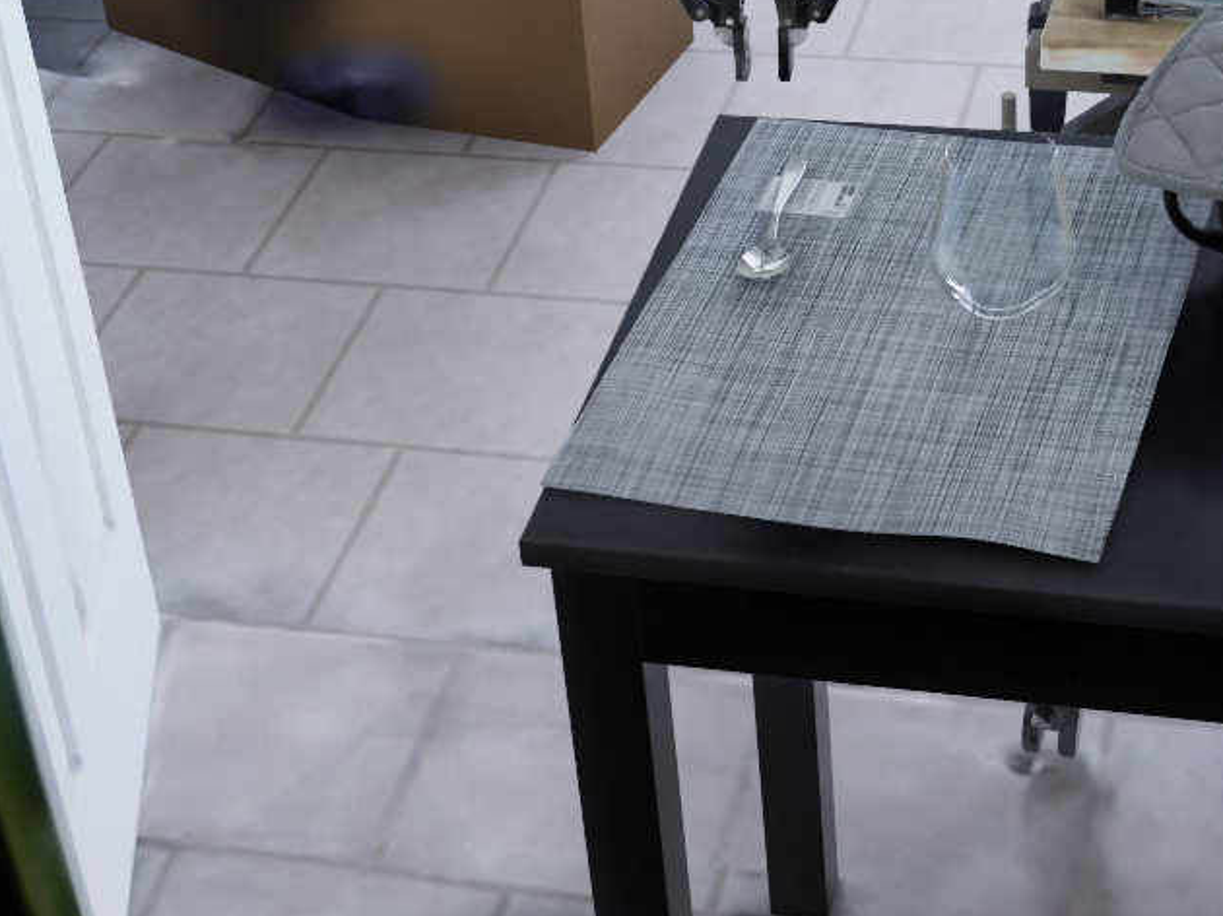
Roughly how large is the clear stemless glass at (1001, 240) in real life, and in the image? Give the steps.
Physical span: about 12.0 cm
Edges: (1001, 126), (1001, 320)
Apparent span = 320 - 126 = 194 px
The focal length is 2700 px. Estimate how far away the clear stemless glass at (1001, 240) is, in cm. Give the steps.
Distance = focal length * physical span / apparent span = 2700 * 12.0 / 194 = 167.0 cm
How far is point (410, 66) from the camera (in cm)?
344.2
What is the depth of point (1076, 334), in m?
1.669
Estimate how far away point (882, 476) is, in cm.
156.3
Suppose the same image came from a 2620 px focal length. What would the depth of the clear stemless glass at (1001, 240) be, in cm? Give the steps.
Distance = focal length * physical span / apparent span = 2620 * 12.0 / 194 = 162.1 cm
